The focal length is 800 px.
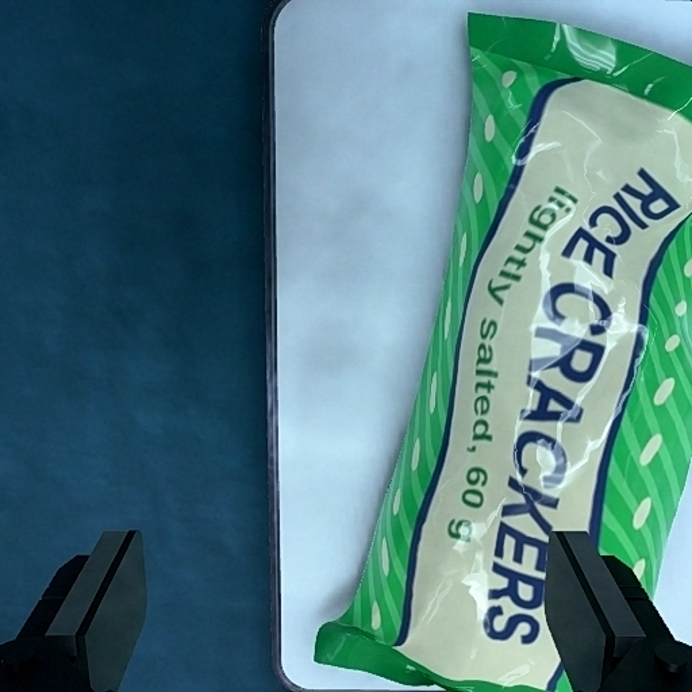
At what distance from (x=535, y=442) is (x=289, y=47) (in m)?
0.121

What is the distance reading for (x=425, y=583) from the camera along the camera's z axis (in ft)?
0.727

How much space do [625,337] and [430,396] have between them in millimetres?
57

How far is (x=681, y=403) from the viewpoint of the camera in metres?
0.205

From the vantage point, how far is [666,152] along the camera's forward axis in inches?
7.96

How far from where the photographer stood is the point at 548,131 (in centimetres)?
18.9

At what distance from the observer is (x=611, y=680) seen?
0.390ft

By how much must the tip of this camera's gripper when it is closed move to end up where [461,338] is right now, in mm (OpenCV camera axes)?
(31, -48, 35)

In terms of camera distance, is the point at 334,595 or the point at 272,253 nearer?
the point at 272,253

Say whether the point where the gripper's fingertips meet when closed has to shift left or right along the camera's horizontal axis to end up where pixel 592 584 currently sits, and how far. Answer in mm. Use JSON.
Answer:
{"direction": "right", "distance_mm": 45}

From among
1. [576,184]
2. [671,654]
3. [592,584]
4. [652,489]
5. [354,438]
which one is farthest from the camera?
[354,438]

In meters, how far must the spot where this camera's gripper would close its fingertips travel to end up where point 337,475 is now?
0.073

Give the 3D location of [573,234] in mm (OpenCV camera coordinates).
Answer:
(55, -27, 191)

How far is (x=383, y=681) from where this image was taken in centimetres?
27.1

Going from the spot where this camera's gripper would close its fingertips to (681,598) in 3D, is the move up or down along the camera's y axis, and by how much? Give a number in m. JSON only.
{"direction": "down", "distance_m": 0.037}

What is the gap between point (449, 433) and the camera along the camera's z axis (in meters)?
0.213

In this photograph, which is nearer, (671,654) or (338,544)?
(671,654)

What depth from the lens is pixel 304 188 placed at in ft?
0.727

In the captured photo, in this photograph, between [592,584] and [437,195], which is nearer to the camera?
[592,584]

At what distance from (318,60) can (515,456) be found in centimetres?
11.6

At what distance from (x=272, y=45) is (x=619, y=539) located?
0.524 feet

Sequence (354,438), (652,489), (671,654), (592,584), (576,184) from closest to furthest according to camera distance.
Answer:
(671,654) < (592,584) < (576,184) < (652,489) < (354,438)

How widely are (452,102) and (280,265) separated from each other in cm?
6.5

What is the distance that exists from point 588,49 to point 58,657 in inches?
6.97

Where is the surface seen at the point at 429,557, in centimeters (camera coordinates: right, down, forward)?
(2.3, 5.8, 21.9)

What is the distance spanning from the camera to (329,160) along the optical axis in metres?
0.219

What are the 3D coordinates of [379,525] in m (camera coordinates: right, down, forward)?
(0.010, 0.054, 0.241)
